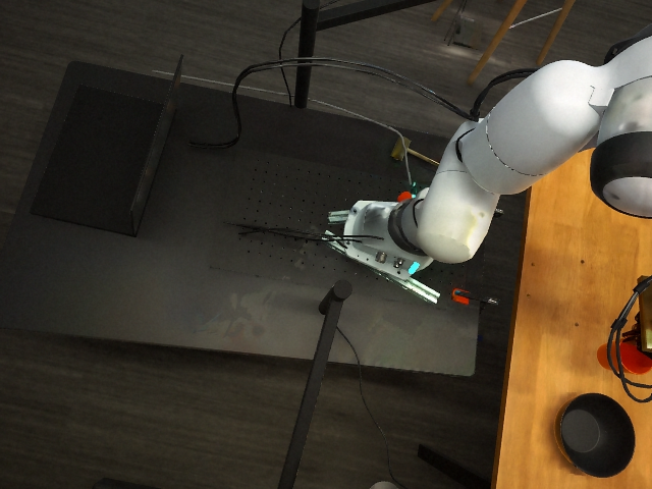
which farther the surface at (x=420, y=206) vs the surface at (x=517, y=327)	The surface at (x=517, y=327)
range to the stool near (x=496, y=41)	1900 millimetres
farther from lens, the surface at (x=92, y=256) or the surface at (x=588, y=129)	The surface at (x=92, y=256)
the black bowl near (x=581, y=424) depth	1074 millimetres
the surface at (x=226, y=256) distance from viewpoint	1084 millimetres
camera-to-surface at (x=611, y=379) distance	1114 millimetres
